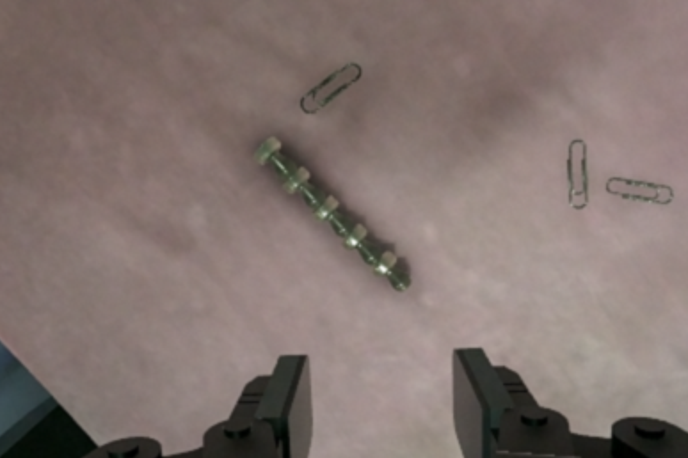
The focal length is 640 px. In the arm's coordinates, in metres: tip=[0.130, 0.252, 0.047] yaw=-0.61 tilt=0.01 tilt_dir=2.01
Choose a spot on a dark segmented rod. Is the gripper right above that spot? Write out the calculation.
Dark segmented rod: at (368, 252)
Going straight down, the gripper lands at: (376, 282)
Gap right in the image: about -0.003 m
Gap up in the image: about 0.015 m
Image right, in the arm's axes = (cos(yaw), sin(yaw)) = (cos(-0.61), sin(-0.61)) = (0.820, -0.573)
Image up, in the arm's axes = (-sin(yaw), cos(yaw)) = (0.573, 0.820)
Move = gap right * image right + gap up * image up = -0.003 * (0.820, -0.573) + 0.015 * (0.573, 0.820) = (0.006, 0.014) m
Target = tip + move = (0.130, 0.252) + (0.006, 0.014) = (0.136, 0.266) m
Distance to move = sqrt(0.006^2 + 0.014^2) = 0.015 m
Lined up (within 0.02 m)? 0.015 < 0.02, so yes
